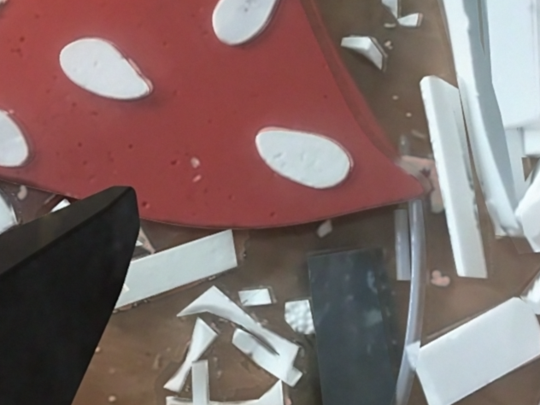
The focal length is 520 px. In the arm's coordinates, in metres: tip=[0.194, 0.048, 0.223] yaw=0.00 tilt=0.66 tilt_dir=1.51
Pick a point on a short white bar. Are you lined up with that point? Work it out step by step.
Short white bar: pixel (167, 275)
Going straight down, the gripper lands at: (300, 261)
Offset right in the image ≈ -0.081 m
Offset up in the image ≈ -0.011 m
Image right, in the arm's axes = (cos(yaw), sin(yaw)) = (cos(0.00), sin(0.00)) = (1.000, 0.000)
Image up, in the arm's axes = (-sin(yaw), cos(yaw)) = (0.000, 1.000)
Move = offset right * image right + offset up * image up = -0.081 * (1.000, 0.000) + (-0.011) * (0.000, 1.000) = (-0.081, -0.011) m
Goal = tip + move = (0.194, 0.048) + (-0.081, -0.011) = (0.113, 0.037) m
Length of the move = sqrt((-0.081)^2 + (-0.011)^2) = 0.082 m
Lined up (within 0.02 m)? 0.082 >= 0.02, so no
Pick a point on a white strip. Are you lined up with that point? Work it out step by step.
White strip: pixel (508, 14)
Going straight down, the gripper lands at: (300, 261)
Offset right in the image ≈ 0.136 m
Offset up in the image ≈ 0.166 m
Image right, in the arm's axes = (cos(yaw), sin(yaw)) = (cos(0.00), sin(0.00)) = (1.000, 0.000)
Image up, in the arm's axes = (-sin(yaw), cos(yaw)) = (0.000, 1.000)
Move = offset right * image right + offset up * image up = 0.136 * (1.000, 0.000) + 0.166 * (0.000, 1.000) = (0.136, 0.166) m
Goal = tip + move = (0.194, 0.048) + (0.136, 0.166) = (0.330, 0.214) m
Length of the move = sqrt(0.136^2 + 0.166^2) = 0.215 m
Lined up (within 0.02 m)? 0.215 >= 0.02, so no
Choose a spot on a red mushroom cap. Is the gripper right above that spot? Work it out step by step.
Red mushroom cap: pixel (104, 14)
Going straight down, the gripper lands at: (300, 261)
Offset right in the image ≈ -0.130 m
Offset up in the image ≈ 0.154 m
Image right, in the arm's axes = (cos(yaw), sin(yaw)) = (cos(0.00), sin(0.00)) = (1.000, 0.000)
Image up, in the arm's axes = (-sin(yaw), cos(yaw)) = (0.000, 1.000)
Move = offset right * image right + offset up * image up = -0.130 * (1.000, 0.000) + 0.154 * (0.000, 1.000) = (-0.130, 0.154) m
Goal = tip + move = (0.194, 0.048) + (-0.130, 0.154) = (0.064, 0.202) m
Length of the move = sqrt((-0.130)^2 + 0.154^2) = 0.202 m
Lined up (within 0.02 m)? 0.202 >= 0.02, so no
